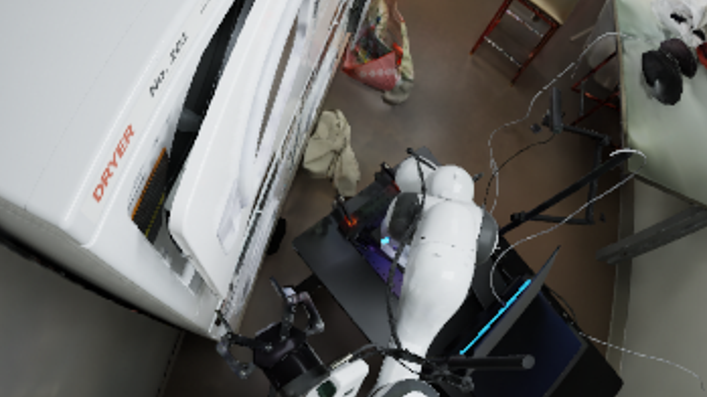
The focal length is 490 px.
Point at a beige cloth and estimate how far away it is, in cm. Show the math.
Pixel: (327, 152)
Edges: (308, 143), (356, 159)
Size in the image = sqrt((356 - 308)^2 + (159 - 143)^2) = 51 px
Physical size ≈ 25.9 cm
Depth = focal length * physical size / size in the image = 490 * 25.9 / 51 = 248.8 cm
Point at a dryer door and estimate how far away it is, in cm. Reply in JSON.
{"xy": [246, 144], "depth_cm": 54.6}
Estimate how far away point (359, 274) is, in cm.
149.6
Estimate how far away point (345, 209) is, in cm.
153.9
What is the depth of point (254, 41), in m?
0.445
